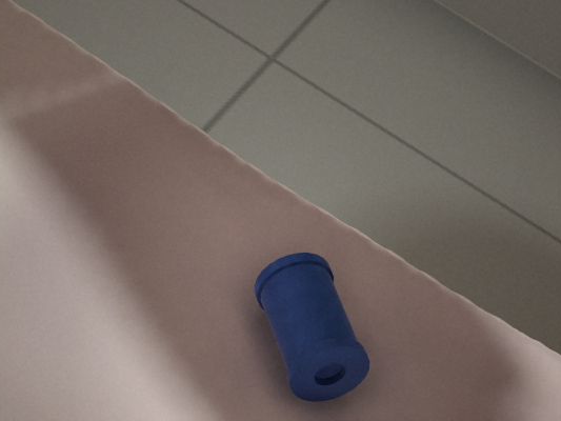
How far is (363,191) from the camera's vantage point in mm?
1922

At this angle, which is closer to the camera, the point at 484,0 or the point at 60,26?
the point at 60,26

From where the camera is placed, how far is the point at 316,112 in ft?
6.572

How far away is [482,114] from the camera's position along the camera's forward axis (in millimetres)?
2141

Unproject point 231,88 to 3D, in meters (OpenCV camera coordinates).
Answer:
(-0.056, -0.137, 1.971)

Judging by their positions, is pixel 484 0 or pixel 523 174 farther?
pixel 484 0

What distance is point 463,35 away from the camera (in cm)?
227.1

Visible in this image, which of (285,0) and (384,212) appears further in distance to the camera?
(285,0)

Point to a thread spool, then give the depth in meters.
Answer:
(326,347), 0.451 meters

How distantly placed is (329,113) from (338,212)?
178mm

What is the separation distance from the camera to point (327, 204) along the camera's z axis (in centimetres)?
187.7

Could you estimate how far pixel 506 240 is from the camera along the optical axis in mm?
1958

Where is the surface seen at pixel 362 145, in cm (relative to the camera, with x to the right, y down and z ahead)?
(9.3, -7.3, 198.8)

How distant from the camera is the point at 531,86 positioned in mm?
2238

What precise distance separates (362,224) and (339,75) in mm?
272

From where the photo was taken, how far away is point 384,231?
6.173ft

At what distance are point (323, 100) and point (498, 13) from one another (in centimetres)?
36.7

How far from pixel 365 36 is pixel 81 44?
41.1 centimetres
